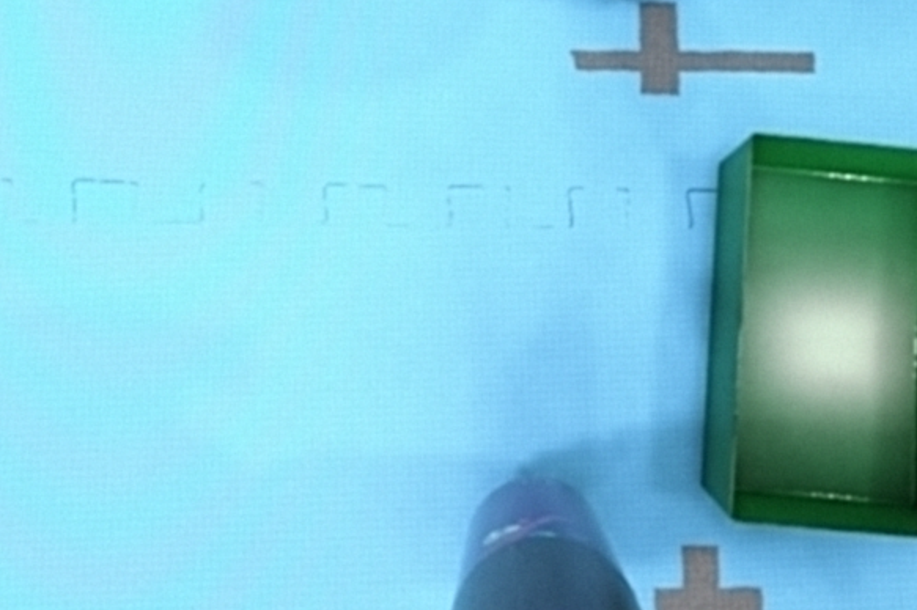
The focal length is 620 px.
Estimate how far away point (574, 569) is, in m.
0.16
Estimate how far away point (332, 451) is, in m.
0.29
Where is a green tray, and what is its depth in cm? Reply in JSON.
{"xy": [905, 327], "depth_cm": 30.0}
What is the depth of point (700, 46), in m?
0.32
